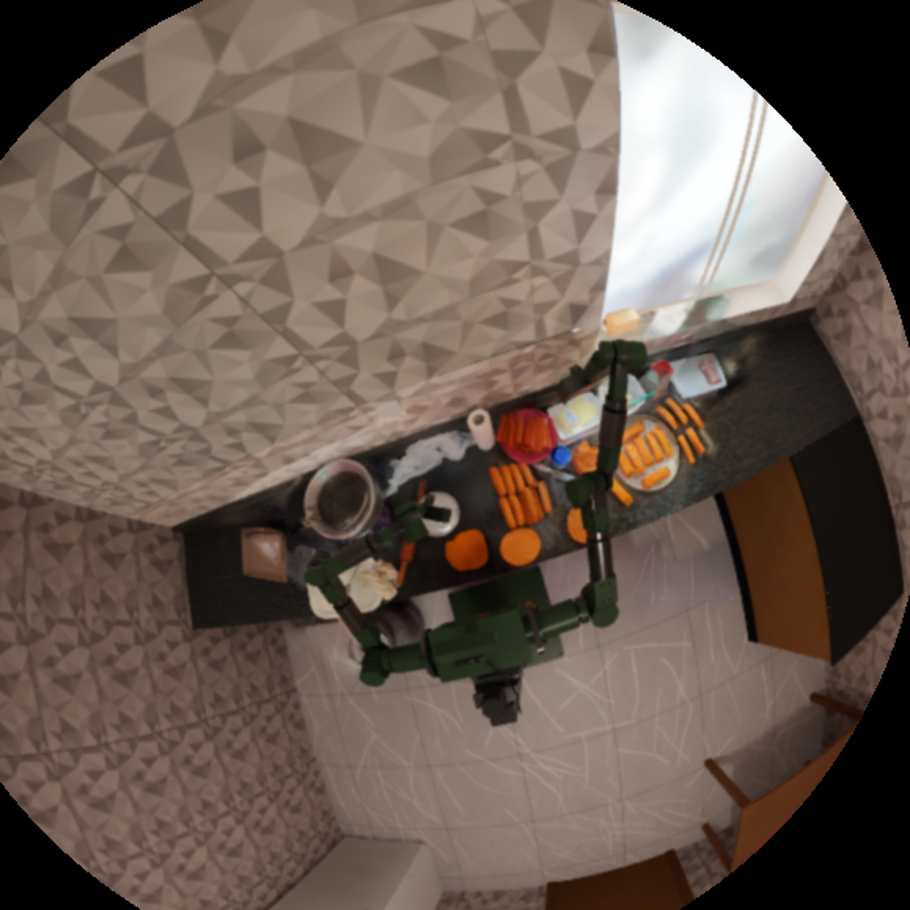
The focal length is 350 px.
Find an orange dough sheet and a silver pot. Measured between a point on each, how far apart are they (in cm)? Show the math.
Orange dough sheet: pixel (462, 547), depth ≈ 127.4 cm
Silver pot: pixel (346, 502), depth ≈ 139.3 cm
Difference across the image ≈ 47.4 cm
Depth difference = 139.3 − 127.4 = 11.9 cm
Distance = √(difference across the image² + depth difference²) = √(47.4² + 11.9²) = 48.9 cm
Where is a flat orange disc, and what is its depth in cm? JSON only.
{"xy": [514, 549], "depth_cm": 121.3}
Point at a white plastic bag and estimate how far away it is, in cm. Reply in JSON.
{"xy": [432, 447], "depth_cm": 137.4}
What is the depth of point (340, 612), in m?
1.03
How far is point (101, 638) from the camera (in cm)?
105.8
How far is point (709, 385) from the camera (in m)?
1.08
